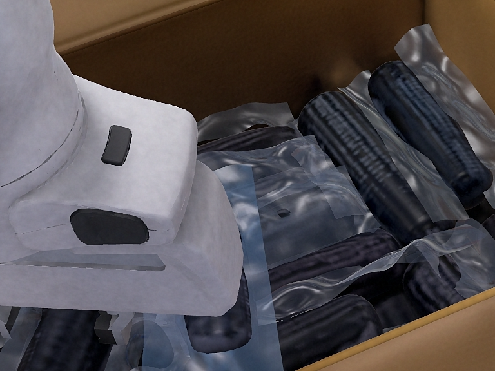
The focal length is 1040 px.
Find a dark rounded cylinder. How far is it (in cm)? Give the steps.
Location: (462, 151)
Edge pixels: (407, 143), (478, 92)
Size in the image = √((478 − 407)² + (143 − 92)²) = 87 px
Real size ≈ 6.5 cm
Depth = focal length × real size / size in the image = 1040 × 6.5 / 87 = 77.7 cm
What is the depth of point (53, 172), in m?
0.423
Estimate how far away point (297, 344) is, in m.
0.624
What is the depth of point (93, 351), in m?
0.546
